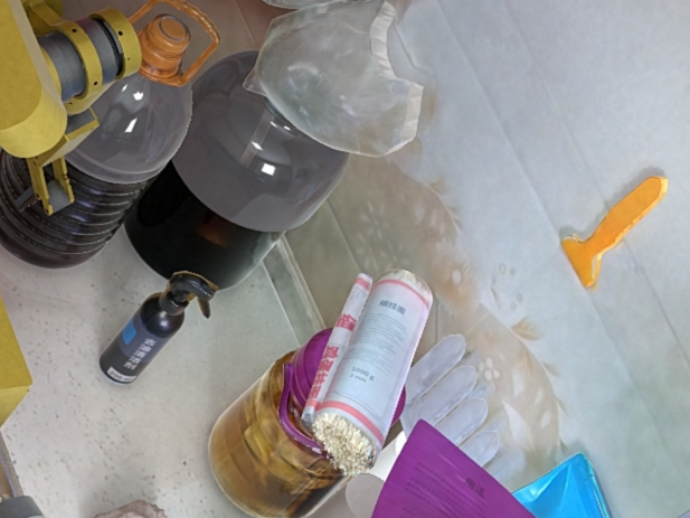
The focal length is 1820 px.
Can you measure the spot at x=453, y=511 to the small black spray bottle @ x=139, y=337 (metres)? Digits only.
0.46
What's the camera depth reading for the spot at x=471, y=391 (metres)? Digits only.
1.96
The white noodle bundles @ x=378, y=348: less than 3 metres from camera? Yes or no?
yes
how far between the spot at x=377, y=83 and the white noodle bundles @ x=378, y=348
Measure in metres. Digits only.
0.28
